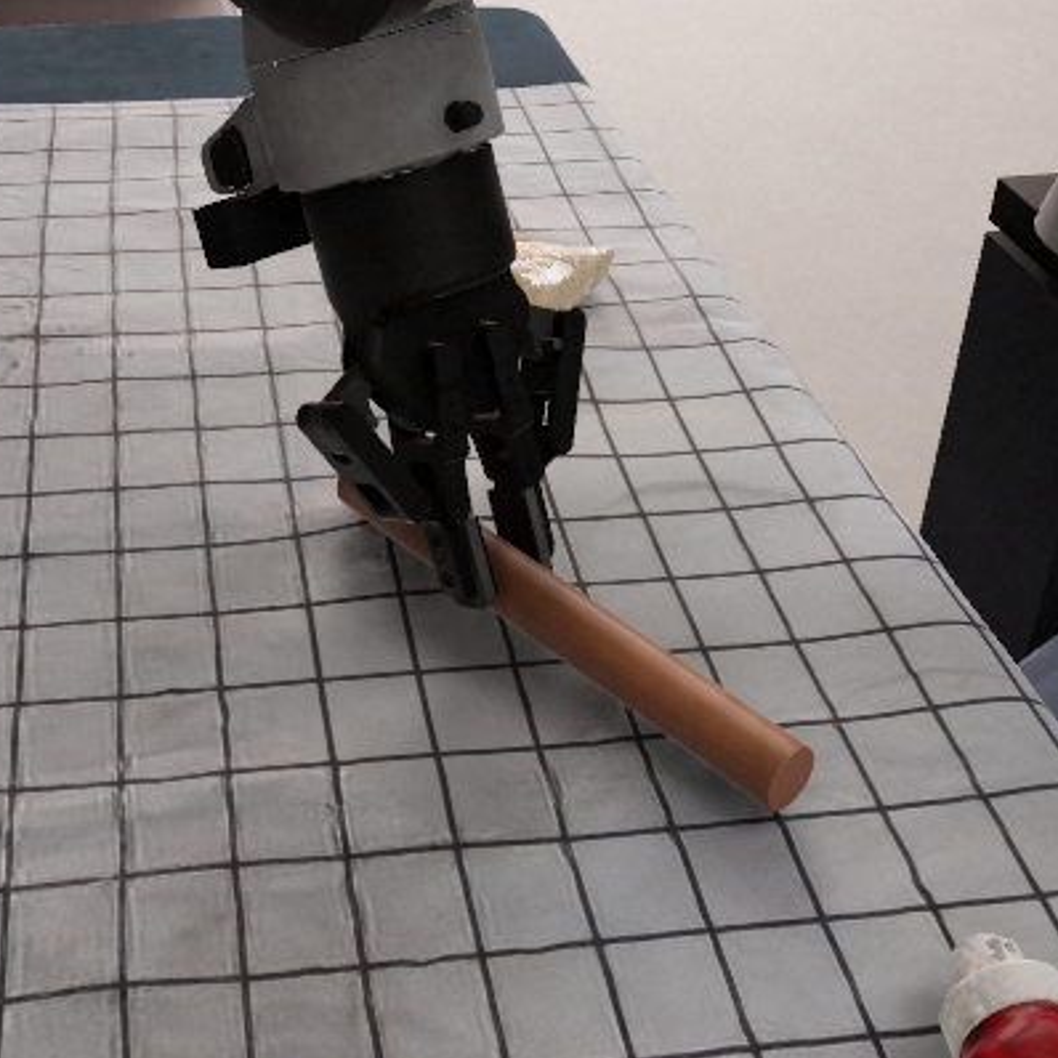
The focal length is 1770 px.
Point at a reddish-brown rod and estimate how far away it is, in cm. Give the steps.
Position in the image: (634, 681)
Edge pixels: (494, 576), (802, 787)
Apparent size = √((802 − 494)² + (787 − 576)²) = 373 px
Actual size ≈ 14.5 cm
Distance from the camera = focal length × actual size / apparent size = 1770 × 14.5 / 373 = 68.8 cm
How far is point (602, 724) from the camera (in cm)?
66.6
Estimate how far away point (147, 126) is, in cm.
112.9
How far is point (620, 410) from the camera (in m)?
0.86
